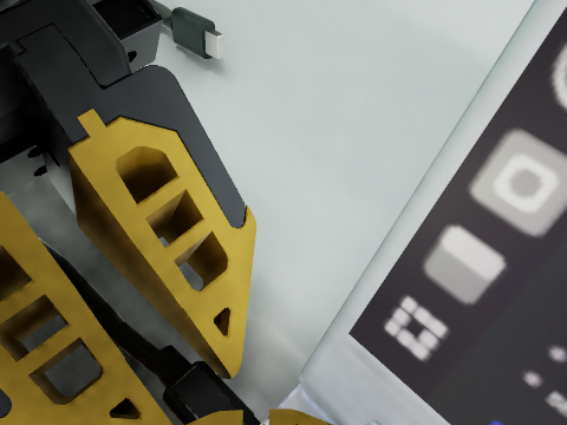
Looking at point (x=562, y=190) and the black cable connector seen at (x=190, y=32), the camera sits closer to point (x=562, y=190).
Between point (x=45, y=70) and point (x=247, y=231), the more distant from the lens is point (x=247, y=231).
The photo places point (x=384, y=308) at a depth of 0.09 m.
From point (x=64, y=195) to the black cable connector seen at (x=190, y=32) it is 0.09 m.
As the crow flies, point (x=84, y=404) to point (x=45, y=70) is 0.06 m.
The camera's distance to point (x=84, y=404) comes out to 0.10 m.
